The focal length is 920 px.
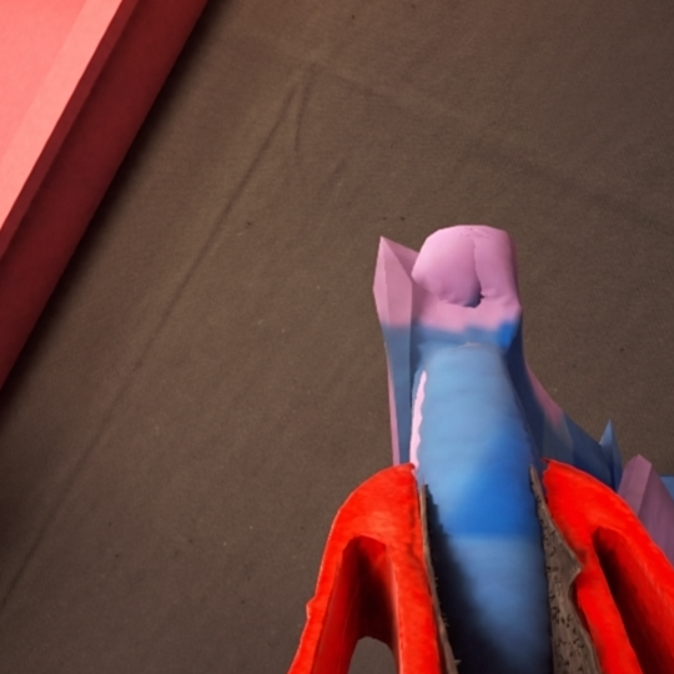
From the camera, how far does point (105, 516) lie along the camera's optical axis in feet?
1.351

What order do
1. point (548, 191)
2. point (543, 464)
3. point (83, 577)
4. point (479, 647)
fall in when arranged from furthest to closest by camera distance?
point (83, 577), point (548, 191), point (543, 464), point (479, 647)

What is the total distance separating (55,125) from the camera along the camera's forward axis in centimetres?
40.8

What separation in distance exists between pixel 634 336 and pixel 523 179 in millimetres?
76

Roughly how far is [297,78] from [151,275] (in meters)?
0.113

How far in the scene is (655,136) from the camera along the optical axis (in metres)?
0.329

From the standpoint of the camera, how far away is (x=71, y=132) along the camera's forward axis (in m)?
0.433

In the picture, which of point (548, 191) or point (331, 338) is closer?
point (548, 191)

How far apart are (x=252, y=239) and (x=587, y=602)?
34.6 cm

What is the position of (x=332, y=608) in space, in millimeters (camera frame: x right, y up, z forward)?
(0, -23, 78)

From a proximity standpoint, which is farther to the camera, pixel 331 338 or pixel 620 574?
pixel 331 338

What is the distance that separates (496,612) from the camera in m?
0.081

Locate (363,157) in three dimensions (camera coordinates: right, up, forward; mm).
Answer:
(11, 76, 390)

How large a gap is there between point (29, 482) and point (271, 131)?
7.92 inches

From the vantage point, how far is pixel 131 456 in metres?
0.413

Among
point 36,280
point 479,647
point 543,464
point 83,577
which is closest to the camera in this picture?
point 479,647

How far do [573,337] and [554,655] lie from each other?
25.3 centimetres

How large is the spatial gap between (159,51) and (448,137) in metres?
0.165

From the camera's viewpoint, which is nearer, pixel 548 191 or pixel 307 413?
pixel 548 191

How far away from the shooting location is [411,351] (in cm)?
10.8

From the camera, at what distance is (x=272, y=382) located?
0.385 metres

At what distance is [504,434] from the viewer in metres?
0.089

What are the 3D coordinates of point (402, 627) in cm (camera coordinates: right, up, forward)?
(0.5, -2.3, 7.3)
